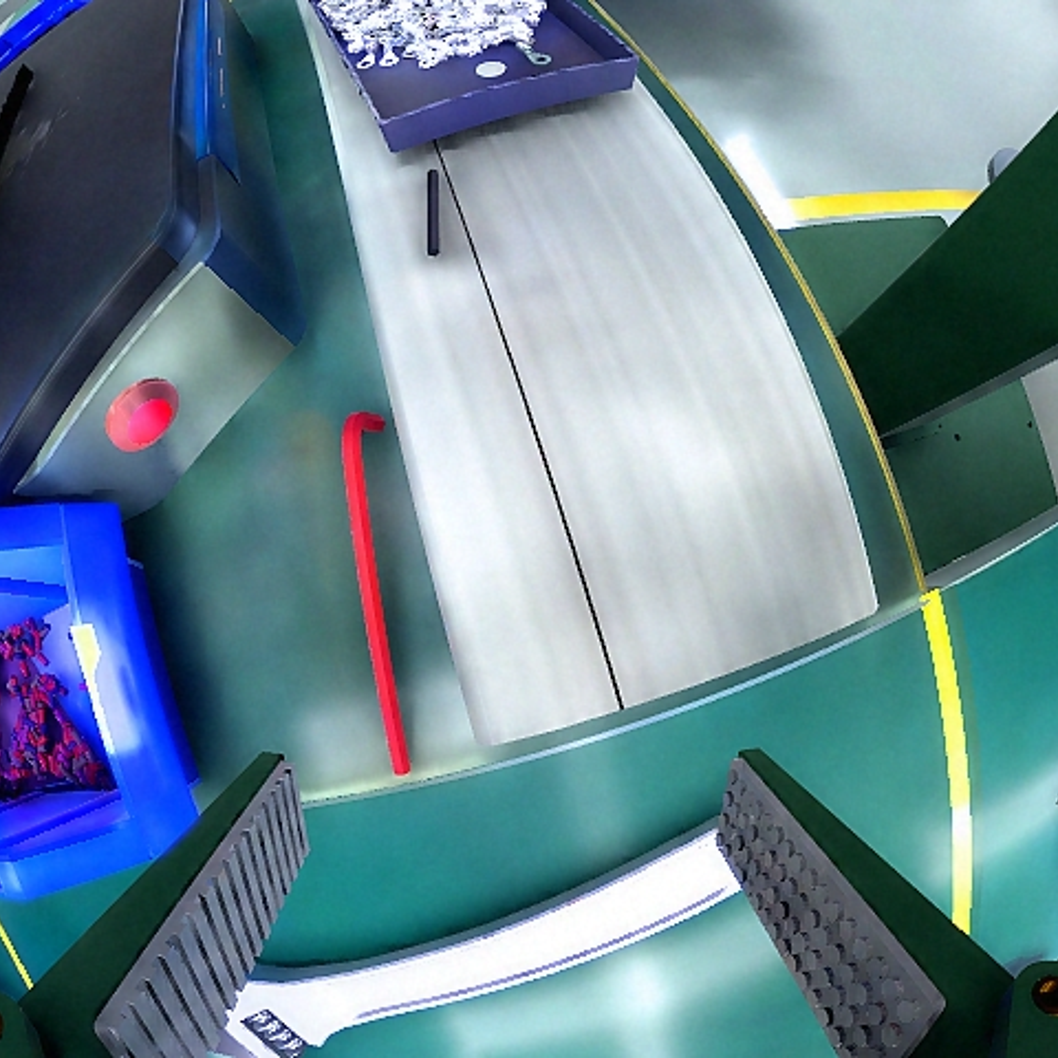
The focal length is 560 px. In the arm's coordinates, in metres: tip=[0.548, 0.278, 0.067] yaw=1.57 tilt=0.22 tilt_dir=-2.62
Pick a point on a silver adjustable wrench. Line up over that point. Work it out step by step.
Silver adjustable wrench: pixel (616, 909)
Where the gripper would land: (523, 736)
Offset right in the picture ≈ 0.032 m
Offset up in the picture ≈ -0.070 m
Picture right, in the arm's axes = (cos(yaw), sin(yaw)) = (cos(1.57), sin(1.57)) = (0.001, 1.000)
Picture up, in the arm's axes = (-sin(yaw), cos(yaw)) = (-1.000, 0.001)
Move = offset right × picture right + offset up × picture up = 0.032 × (0.001, 1.000) + (-0.070) × (-1.000, 0.001) = (0.070, 0.032) m
Goal = tip + move = (0.548, 0.278) + (0.070, 0.032) = (0.618, 0.310) m
Length of the move = √(0.070² + 0.032²) = 0.077 m
Lined up before moving (within 0.02 m)? 0.077 ≥ 0.02, so no
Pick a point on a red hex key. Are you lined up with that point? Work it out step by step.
Red hex key: pixel (349, 452)
Where the gripper would land: (523, 736)
Offset right in the picture ≈ -0.053 m
Offset up in the picture ≈ 0.082 m
Picture right, in the arm's axes = (cos(yaw), sin(yaw)) = (cos(1.57), sin(1.57)) = (0.001, 1.000)
Picture up, in the arm's axes = (-sin(yaw), cos(yaw)) = (-1.000, 0.001)
Move = offset right × picture right + offset up × picture up = -0.053 × (0.001, 1.000) + 0.082 × (-1.000, 0.001) = (-0.082, -0.053) m
Goal = tip + move = (0.548, 0.278) + (-0.082, -0.053) = (0.466, 0.225) m
Length of the move = √((-0.082)² + (-0.053)²) = 0.098 m
Lined up (within 0.02 m)? 0.098 ≥ 0.02, so no
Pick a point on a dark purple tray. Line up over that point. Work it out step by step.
Dark purple tray: pixel (430, 111)
Where the gripper would land: (523, 736)
Offset right in the picture ≈ -0.029 m
Offset up in the picture ≈ 0.200 m
Picture right, in the arm's axes = (cos(yaw), sin(yaw)) = (cos(1.57), sin(1.57)) = (0.001, 1.000)
Picture up, in the arm's axes = (-sin(yaw), cos(yaw)) = (-1.000, 0.001)
Move = offset right × picture right + offset up × picture up = -0.029 × (0.001, 1.000) + 0.200 × (-1.000, 0.001) = (-0.200, -0.029) m
Goal = tip + move = (0.548, 0.278) + (-0.200, -0.029) = (0.348, 0.249) m
Length of the move = √((-0.200)² + (-0.029)²) = 0.202 m
Lined up before moving (within 0.02 m)? 0.202 ≥ 0.02, so no
